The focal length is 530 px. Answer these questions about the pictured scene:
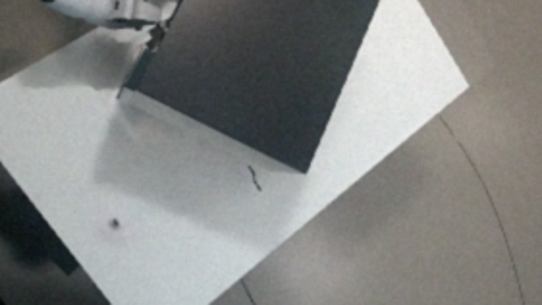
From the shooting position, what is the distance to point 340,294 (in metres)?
2.525

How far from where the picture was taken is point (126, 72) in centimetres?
149.5

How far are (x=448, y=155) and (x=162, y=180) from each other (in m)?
1.734

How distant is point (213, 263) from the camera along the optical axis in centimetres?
156.8

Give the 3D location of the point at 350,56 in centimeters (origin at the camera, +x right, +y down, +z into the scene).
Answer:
(21.0, -25.2, 135.8)

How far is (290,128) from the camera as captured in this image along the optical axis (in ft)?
4.268

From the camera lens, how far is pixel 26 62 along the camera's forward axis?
6.924ft

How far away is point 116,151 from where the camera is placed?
1.486 meters

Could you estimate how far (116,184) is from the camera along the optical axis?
1486 mm

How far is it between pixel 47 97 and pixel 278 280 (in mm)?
1390

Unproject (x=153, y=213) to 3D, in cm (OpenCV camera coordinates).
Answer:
(-32.8, 16.8, 151.6)

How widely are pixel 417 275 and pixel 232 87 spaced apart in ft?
5.932

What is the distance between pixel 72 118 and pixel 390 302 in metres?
1.817

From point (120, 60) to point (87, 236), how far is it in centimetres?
49.0

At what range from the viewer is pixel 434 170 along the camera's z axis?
8.869ft

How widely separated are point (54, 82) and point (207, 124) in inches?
19.47

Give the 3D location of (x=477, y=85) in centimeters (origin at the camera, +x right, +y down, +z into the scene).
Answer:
(113.0, -36.6, 279.8)

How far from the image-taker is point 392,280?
261.5cm
